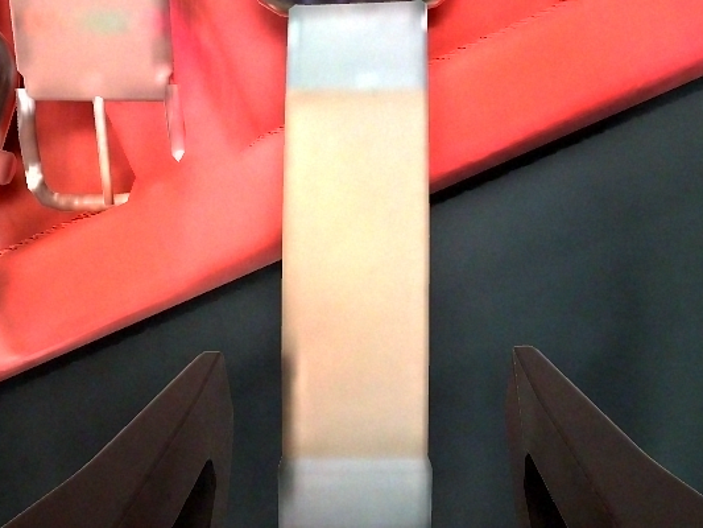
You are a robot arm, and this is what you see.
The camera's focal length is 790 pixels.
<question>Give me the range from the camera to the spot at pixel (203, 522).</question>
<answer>The z-distance from the camera to the spot at pixel (203, 522) is 101mm.</answer>
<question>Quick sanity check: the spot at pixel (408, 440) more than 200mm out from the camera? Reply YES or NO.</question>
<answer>NO</answer>
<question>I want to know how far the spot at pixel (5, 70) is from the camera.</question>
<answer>The photo places the spot at pixel (5, 70) at a depth of 121mm.</answer>
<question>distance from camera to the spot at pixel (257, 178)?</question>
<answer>The camera depth at the spot at pixel (257, 178) is 118mm.</answer>
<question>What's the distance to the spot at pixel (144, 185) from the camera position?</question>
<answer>From the viewpoint of this photo, the spot at pixel (144, 185) is 119mm away.</answer>
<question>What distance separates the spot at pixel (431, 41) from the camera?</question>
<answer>In camera coordinates, the spot at pixel (431, 41) has a depth of 130mm.</answer>
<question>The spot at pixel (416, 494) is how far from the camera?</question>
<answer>Along the camera's viewing axis, the spot at pixel (416, 494) is 112mm out.</answer>
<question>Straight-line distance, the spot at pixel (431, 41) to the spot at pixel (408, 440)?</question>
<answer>The direct distance between the spot at pixel (431, 41) and the spot at pixel (408, 440) works out to 64mm.</answer>
